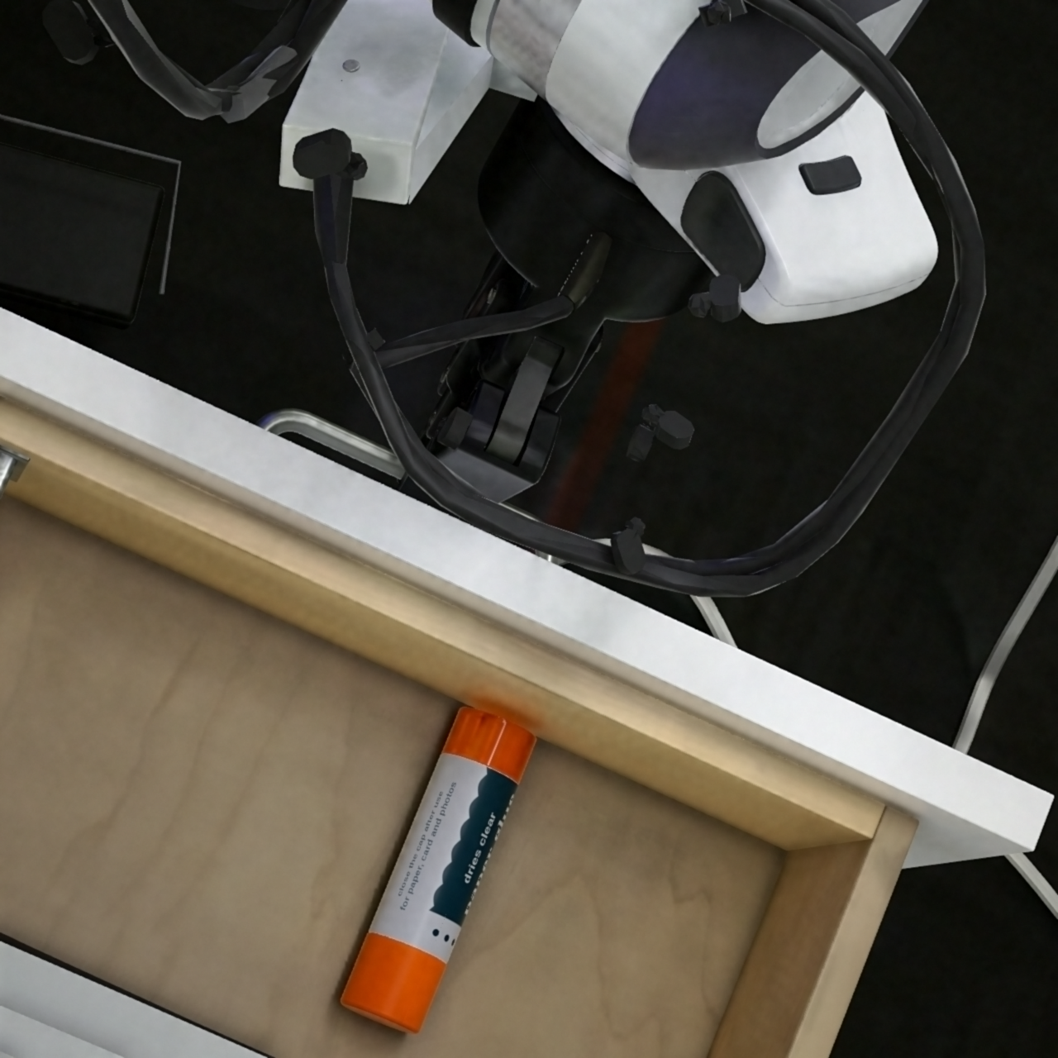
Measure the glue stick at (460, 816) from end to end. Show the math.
Actual span ≈ 7.8 cm
Edge pixels: (408, 944), (501, 717)
Apparent span = √((501 − 408)² + (944 − 717)²) = 245 px
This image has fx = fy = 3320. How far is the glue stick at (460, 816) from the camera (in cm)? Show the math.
Distance = focal length × actual span ÷ apparent span = 3320 × 7.8 ÷ 245 = 105.7 cm
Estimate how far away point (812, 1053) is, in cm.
101.3
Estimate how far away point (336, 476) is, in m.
0.980
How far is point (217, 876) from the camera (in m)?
1.060
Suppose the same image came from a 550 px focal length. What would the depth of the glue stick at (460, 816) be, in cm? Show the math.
Distance = focal length × actual span ÷ apparent span = 550 × 7.8 ÷ 245 = 17.5 cm
